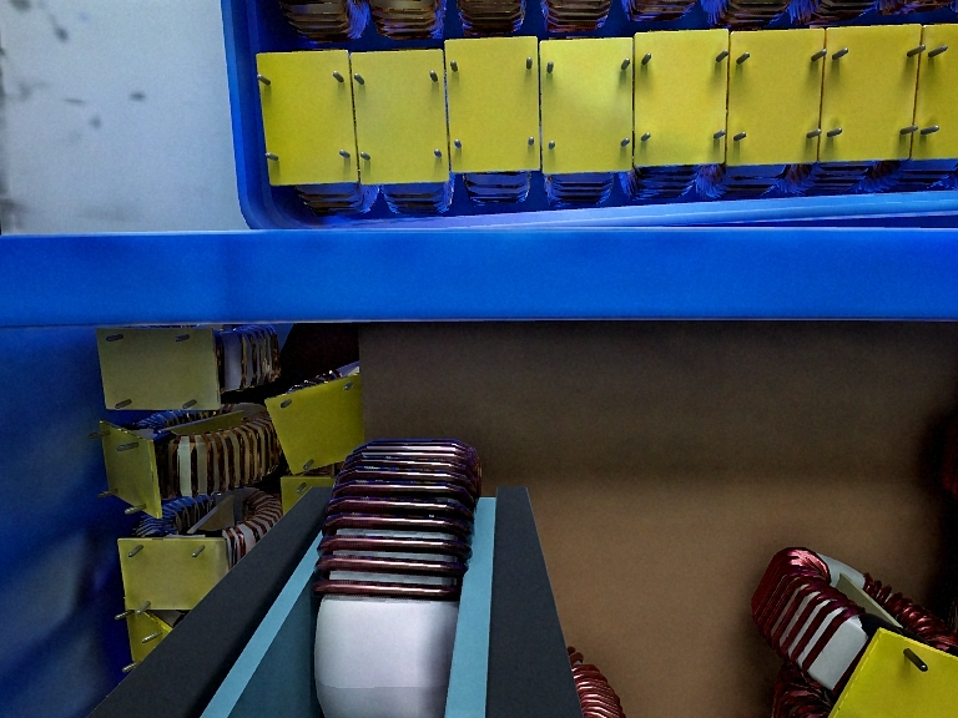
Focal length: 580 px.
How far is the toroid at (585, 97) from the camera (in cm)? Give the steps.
Physical span ≈ 3.3 cm
Opposite edges: (585, 37), (587, 205)
Span in pixels = √((587 - 585)² + (205 - 37)²) = 168 px
Distance = focal length × physical span / span in pixels = 580 × 3.3 / 168 = 11.4 cm
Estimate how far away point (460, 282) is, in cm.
8.2
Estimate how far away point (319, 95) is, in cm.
11.4
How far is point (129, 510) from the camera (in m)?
0.13
